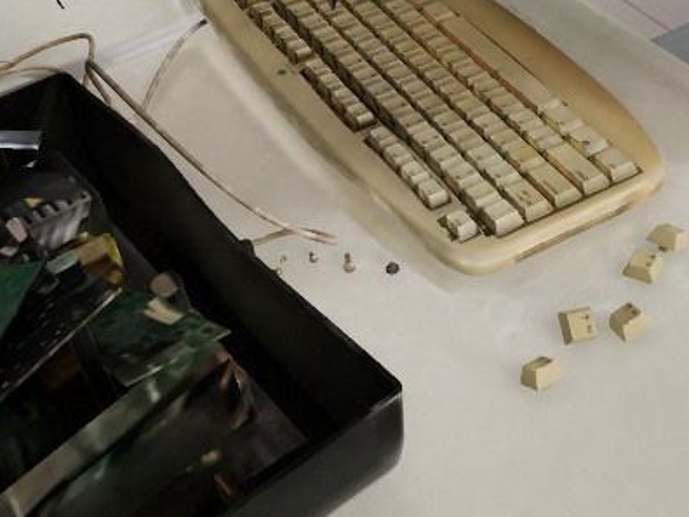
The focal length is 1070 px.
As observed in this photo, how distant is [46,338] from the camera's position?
429mm

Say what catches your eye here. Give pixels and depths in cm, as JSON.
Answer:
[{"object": "beige cord", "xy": [183, 152], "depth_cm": 57.1}]

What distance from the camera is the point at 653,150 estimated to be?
59.8 cm

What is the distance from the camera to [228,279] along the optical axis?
1.735 feet

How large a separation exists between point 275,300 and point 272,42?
0.982 ft

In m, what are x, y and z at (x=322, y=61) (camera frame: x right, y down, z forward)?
(-0.014, -0.125, 0.682)

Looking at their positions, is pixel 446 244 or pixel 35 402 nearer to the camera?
pixel 35 402

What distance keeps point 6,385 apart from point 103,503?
61 millimetres

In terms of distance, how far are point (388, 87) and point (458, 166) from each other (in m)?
0.088

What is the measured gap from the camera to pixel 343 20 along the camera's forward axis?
0.715 metres

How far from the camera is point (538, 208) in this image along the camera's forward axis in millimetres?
566

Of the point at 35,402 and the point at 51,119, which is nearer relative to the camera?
the point at 35,402

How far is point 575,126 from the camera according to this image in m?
0.613

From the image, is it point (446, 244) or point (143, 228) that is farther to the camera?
point (143, 228)

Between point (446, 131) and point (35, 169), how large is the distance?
0.751 ft

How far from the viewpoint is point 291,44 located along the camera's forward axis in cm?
69.9

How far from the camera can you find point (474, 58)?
67.5 cm

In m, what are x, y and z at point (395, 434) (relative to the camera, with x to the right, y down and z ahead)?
(0.021, 0.070, 0.429)
